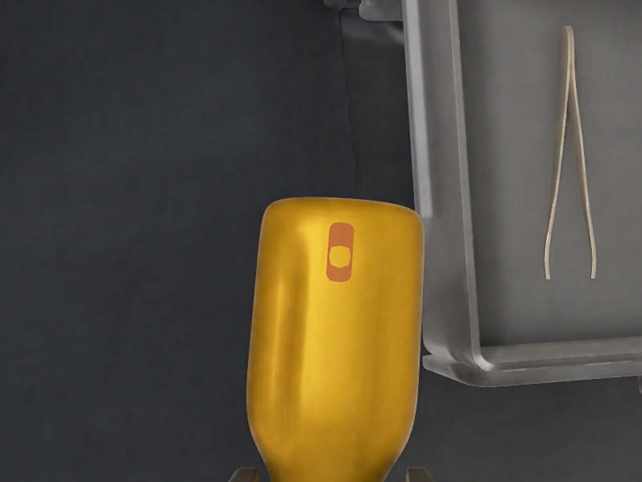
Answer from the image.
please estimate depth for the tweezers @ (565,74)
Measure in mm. 212 millimetres
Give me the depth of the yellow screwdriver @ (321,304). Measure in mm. 124 millimetres
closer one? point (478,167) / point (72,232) point (478,167)
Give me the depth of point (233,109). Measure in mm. 259 millimetres
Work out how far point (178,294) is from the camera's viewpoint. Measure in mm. 254 millimetres
